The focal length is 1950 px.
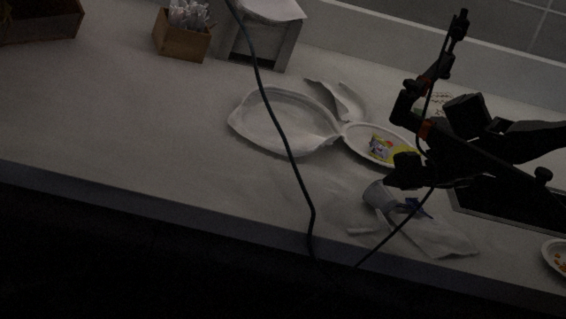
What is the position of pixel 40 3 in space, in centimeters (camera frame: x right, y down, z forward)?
(-44.2, -28.4, 353.9)

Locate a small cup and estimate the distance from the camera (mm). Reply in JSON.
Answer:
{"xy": [378, 200], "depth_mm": 3303}

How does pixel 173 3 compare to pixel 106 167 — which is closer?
pixel 106 167

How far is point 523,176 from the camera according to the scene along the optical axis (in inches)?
115.42

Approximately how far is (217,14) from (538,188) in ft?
3.12

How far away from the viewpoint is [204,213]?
123.36 inches

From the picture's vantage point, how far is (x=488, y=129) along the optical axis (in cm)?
314.5

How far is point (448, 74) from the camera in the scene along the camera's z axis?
318.9 cm

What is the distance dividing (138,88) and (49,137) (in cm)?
30.4

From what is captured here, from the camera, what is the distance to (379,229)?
128.66 inches

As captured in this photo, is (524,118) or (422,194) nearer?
(422,194)

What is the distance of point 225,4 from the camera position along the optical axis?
3631mm

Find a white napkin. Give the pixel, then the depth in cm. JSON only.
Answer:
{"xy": [420, 227], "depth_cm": 331.9}

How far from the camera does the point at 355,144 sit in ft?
11.52

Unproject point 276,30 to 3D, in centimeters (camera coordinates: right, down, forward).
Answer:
(-1.2, -24.0, 362.8)

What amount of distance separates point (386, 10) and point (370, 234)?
0.72 meters

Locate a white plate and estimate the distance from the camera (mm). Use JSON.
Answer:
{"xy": [561, 249], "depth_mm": 3419}

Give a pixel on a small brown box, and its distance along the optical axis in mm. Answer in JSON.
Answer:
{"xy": [170, 39], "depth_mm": 3545}

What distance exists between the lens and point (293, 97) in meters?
3.52

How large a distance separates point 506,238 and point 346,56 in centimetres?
62.2
